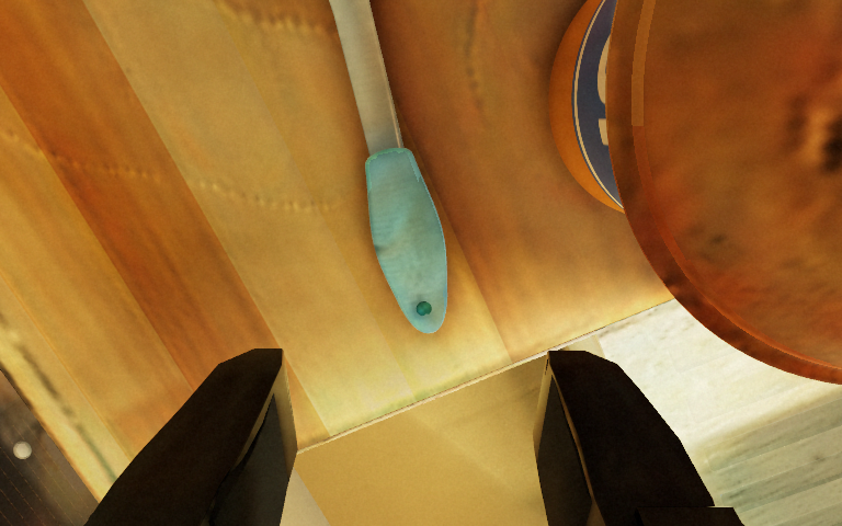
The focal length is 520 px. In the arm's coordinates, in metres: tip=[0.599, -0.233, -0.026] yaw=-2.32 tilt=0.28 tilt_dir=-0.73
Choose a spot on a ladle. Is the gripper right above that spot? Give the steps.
Ladle: pixel (417, 266)
Where the gripper would land: (415, 321)
Offset right in the image ≈ 0.001 m
Offset up in the image ≈ 0.014 m
Image right, in the arm's axes = (cos(yaw), sin(yaw)) = (cos(-2.32), sin(-2.32)) = (-0.681, -0.732)
Image up, in the arm's axes = (-sin(yaw), cos(yaw)) = (0.732, -0.681)
Move = offset right × image right + offset up × image up = 0.001 × (-0.681, -0.732) + 0.014 × (0.732, -0.681) = (0.010, -0.010) m
New position = tip + move = (0.599, -0.233) + (0.010, -0.010) = (0.609, -0.243) m
Distance to move = √(0.010² + (-0.010)²) = 0.014 m
Lined up (within 0.02 m)? 0.014 < 0.02, so yes
